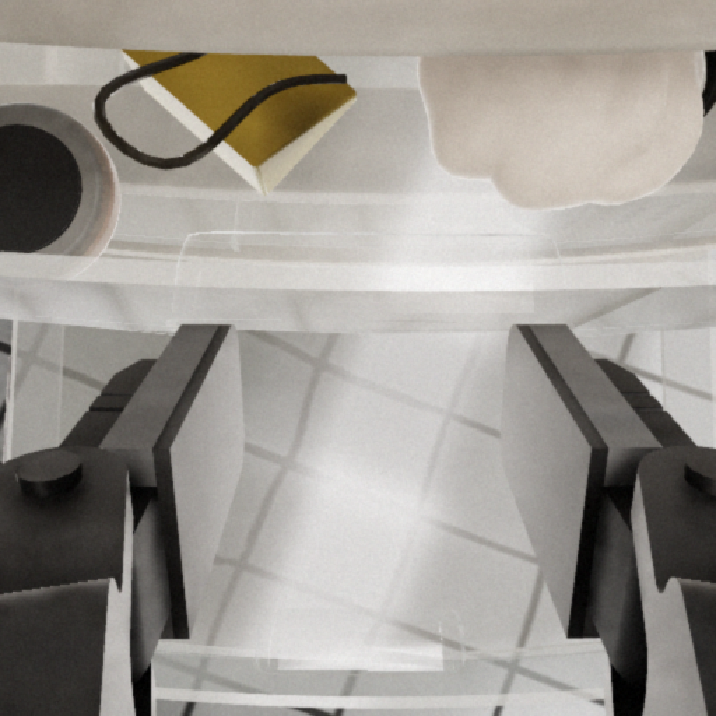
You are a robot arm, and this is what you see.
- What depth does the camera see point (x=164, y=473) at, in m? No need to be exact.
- 0.07 meters.
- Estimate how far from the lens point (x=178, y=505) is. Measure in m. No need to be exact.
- 0.07 meters.
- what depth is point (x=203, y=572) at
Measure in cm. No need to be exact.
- 9 centimeters.
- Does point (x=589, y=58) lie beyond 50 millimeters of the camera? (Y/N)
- Y.
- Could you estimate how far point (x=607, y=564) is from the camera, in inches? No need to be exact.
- 3 inches.
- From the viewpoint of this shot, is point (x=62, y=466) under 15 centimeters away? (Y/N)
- Y.
